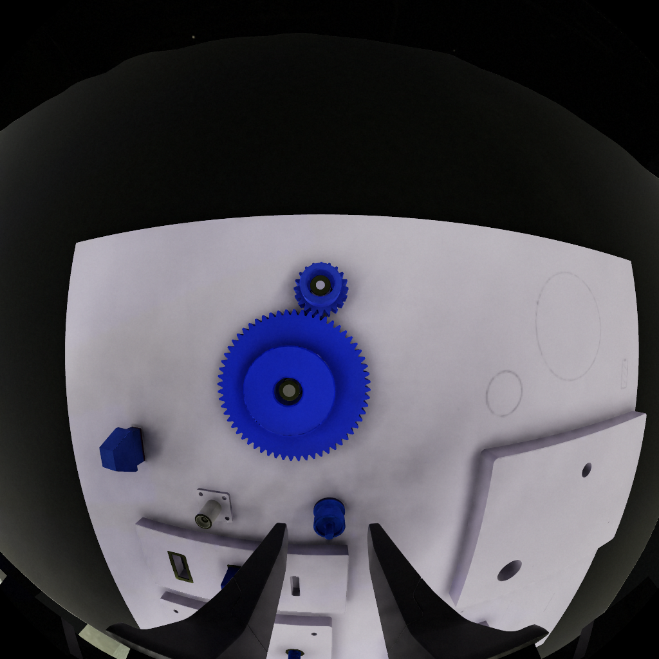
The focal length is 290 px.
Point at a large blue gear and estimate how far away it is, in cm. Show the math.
Position in the image: (303, 338)
Edges: (236, 334), (348, 433)
Size in the image = √((348 - 236)² + (433 - 334)²) = 149 px
True size ≈ 6.0 cm
Depth = focal length × true size / size in the image = 290 × 6.0 / 149 = 11.7 cm
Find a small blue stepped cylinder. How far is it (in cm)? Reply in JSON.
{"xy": [326, 515], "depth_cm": 10.3}
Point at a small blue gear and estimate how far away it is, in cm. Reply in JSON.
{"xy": [328, 270], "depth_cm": 10.4}
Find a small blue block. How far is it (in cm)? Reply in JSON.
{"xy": [121, 449], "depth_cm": 9.9}
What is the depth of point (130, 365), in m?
0.121
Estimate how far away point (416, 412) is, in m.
0.121
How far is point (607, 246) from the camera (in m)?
0.136
